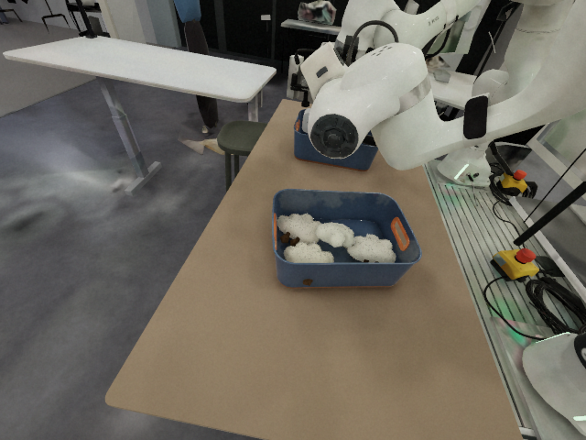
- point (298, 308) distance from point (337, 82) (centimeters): 39.3
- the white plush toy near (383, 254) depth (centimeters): 49.6
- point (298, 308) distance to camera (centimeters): 45.5
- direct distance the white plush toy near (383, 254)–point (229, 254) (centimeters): 32.2
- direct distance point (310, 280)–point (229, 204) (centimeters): 30.5
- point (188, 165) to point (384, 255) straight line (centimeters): 209.9
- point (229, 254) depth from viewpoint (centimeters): 52.6
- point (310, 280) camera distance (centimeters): 45.2
